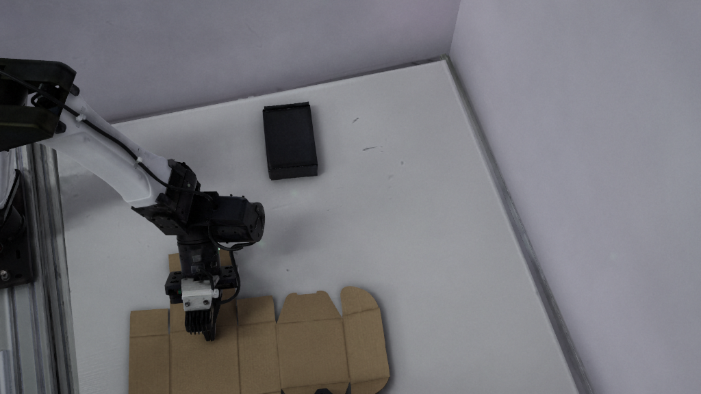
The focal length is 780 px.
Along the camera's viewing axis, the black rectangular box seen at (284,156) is 1.29 metres out.
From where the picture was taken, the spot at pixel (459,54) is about 1.40 metres away.
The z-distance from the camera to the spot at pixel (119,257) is 1.23 metres.
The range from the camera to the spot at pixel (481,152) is 1.33 metres.
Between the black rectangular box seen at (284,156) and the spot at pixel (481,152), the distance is 0.34 metres.
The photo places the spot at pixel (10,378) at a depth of 1.11 metres.
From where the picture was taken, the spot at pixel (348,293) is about 1.19 metres away.
